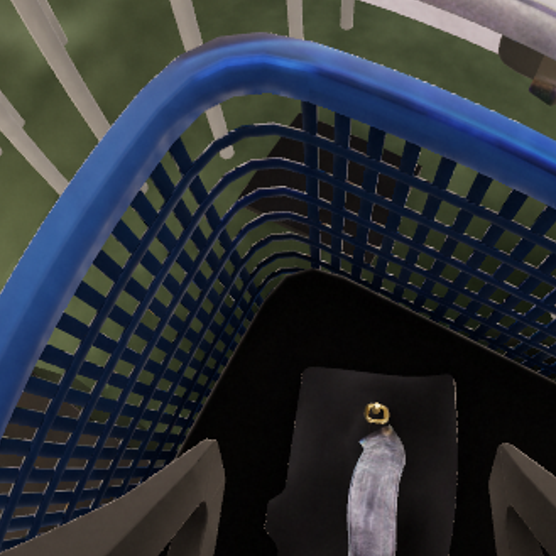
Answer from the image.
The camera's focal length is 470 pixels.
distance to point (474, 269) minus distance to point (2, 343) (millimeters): 118
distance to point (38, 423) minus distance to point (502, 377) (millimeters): -113
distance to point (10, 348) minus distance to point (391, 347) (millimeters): -169
